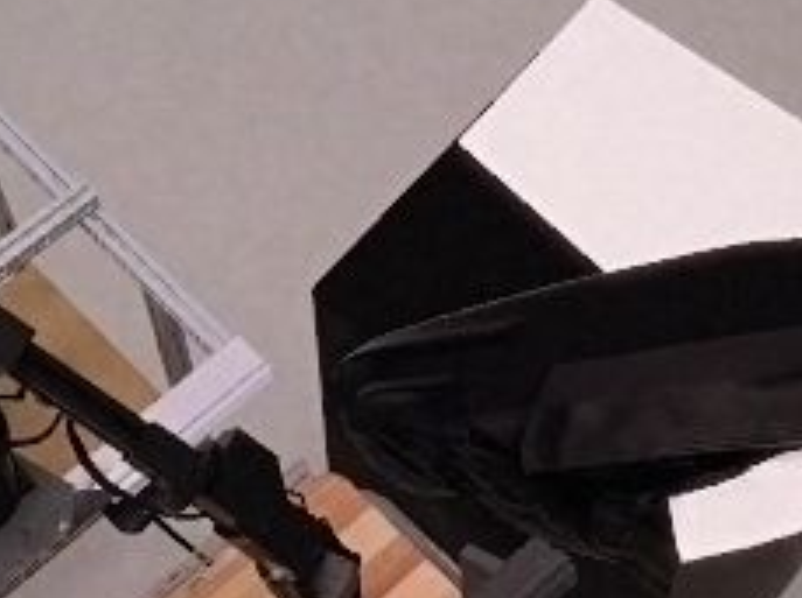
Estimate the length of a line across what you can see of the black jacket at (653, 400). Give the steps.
Physical span ≈ 20.4 cm
Edge pixels: (620, 269), (677, 496)
Apparent span = sqrt((677 - 620)^2 + (496 - 269)^2) = 234 px
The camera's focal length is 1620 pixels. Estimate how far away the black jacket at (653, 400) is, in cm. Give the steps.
Distance from the camera = focal length * physical span / apparent span = 1620 * 20.4 / 234 = 141.2 cm
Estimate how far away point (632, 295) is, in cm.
135.3
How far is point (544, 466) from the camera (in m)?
1.274
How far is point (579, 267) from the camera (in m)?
1.396
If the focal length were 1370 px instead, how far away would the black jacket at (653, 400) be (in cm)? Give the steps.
Distance from the camera = focal length * physical span / apparent span = 1370 * 20.4 / 234 = 119.4 cm
